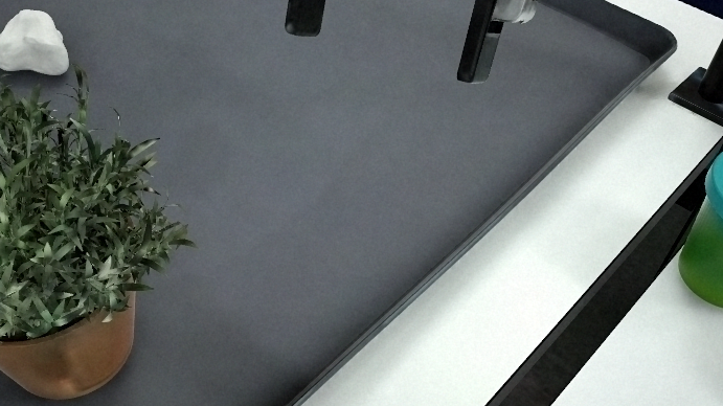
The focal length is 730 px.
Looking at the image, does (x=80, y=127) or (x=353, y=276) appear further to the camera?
(x=353, y=276)

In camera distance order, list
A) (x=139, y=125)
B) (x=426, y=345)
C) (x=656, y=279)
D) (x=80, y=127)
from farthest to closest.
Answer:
1. (x=139, y=125)
2. (x=656, y=279)
3. (x=426, y=345)
4. (x=80, y=127)

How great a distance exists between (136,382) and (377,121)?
0.245m

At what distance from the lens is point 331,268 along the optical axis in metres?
0.429

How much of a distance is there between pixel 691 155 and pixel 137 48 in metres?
0.410

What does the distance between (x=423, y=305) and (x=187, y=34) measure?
30.2 centimetres

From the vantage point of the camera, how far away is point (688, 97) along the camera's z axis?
0.550m

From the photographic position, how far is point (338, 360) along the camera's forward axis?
0.370 metres

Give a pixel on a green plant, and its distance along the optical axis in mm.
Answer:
[52,336], 304 mm

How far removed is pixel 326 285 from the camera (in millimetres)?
421

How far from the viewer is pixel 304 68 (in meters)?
0.555

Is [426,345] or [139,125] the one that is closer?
[426,345]

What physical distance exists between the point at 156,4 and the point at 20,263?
14.00 inches

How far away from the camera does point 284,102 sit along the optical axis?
528mm

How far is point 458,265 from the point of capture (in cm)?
44.0

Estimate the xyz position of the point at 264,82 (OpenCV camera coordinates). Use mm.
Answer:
(-72, -89, 542)

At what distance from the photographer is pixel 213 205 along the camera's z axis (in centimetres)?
45.7

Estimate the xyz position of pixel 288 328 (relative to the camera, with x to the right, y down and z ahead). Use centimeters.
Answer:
(-4.0, 6.9, 40.0)
